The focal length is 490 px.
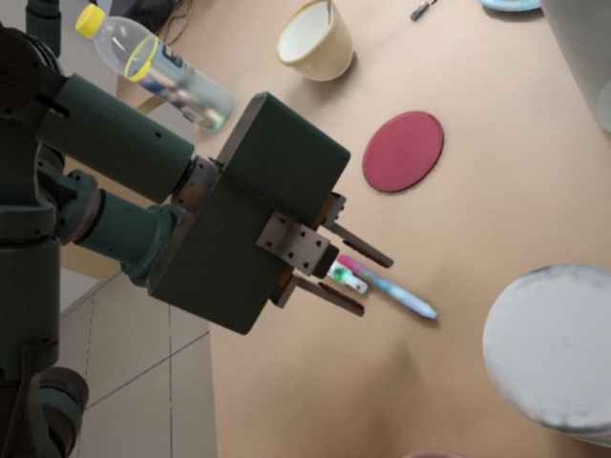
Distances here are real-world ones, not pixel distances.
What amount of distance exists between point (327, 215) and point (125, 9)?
1118 millimetres

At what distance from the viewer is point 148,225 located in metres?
0.831

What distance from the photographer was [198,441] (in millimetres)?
1607

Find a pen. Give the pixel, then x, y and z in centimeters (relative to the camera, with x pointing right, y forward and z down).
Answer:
(404, 296), at (8.5, 42.8, 5.8)

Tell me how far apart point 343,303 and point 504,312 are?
13.6cm

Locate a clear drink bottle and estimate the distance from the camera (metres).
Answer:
[152, 62], 0.665 metres

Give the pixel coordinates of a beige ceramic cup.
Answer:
(311, 33)

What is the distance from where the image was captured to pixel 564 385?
23.9cm

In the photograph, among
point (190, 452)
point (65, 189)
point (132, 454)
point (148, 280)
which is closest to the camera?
point (148, 280)

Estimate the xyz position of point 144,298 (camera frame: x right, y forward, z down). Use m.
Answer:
(-0.703, 2.164, 0.303)

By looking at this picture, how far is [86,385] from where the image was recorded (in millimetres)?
484

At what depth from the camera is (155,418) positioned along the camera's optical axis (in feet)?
5.894

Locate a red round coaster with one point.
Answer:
[390, 171]

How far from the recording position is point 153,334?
79.23 inches

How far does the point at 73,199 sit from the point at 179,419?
3.909 ft

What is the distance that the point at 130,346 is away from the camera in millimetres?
2088

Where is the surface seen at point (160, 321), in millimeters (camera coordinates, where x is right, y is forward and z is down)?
(-589, 2014, 375)

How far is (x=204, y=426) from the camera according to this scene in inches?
63.55

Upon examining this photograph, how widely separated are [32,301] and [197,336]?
61.02 inches

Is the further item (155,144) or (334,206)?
(334,206)

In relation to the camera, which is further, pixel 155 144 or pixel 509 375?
pixel 155 144
